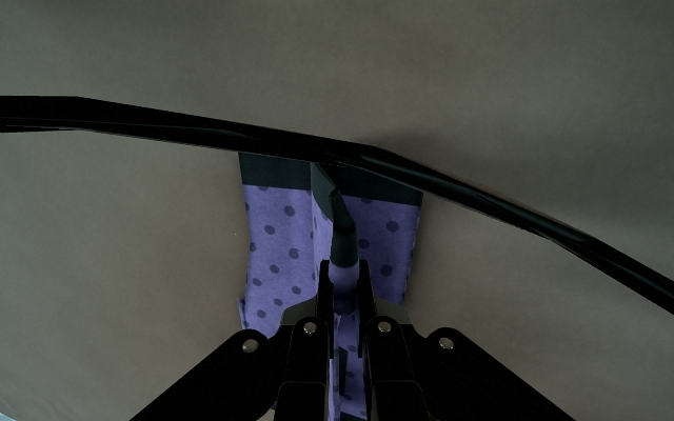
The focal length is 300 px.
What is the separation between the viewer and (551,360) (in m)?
0.213

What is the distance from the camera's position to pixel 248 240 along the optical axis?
0.246 meters

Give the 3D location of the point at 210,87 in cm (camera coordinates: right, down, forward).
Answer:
(-8.2, -7.9, 19.2)

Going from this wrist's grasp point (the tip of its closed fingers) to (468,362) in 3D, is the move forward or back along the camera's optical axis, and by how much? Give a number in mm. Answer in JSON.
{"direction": "back", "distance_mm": 57}

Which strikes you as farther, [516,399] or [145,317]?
[145,317]

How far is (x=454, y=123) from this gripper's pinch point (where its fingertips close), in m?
0.100

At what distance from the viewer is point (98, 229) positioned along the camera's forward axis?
11.68 inches

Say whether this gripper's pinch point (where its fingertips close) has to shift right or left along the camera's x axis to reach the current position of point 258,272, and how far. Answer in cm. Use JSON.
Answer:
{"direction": "left", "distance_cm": 6.8}

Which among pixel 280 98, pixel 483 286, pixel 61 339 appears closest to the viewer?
pixel 280 98

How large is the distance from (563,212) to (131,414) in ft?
2.211

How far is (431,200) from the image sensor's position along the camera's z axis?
18.5cm

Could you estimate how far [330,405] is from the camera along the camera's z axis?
0.220m

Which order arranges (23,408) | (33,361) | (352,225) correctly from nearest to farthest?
(352,225) < (33,361) < (23,408)

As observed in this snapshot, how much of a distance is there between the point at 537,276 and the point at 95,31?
0.331 metres

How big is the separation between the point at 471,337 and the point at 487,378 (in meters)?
0.164

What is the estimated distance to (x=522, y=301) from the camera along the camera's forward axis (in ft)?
0.653

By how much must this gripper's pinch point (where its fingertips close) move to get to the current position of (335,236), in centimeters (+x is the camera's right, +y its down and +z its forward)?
(-0.4, -1.9, -1.7)

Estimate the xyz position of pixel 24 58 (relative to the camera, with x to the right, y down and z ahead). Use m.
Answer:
(-0.240, -0.117, 0.228)

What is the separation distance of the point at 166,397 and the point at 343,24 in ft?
0.563

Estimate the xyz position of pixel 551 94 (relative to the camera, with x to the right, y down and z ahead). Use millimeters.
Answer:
(104, -56, 144)

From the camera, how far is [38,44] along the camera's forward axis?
218mm

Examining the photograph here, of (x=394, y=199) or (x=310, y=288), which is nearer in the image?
(x=394, y=199)

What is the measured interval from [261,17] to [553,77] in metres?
0.153

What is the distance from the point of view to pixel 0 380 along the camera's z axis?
63.1 centimetres

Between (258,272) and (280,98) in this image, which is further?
(258,272)

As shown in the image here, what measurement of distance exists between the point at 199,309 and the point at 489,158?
301 mm

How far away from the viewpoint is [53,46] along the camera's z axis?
21.4 centimetres
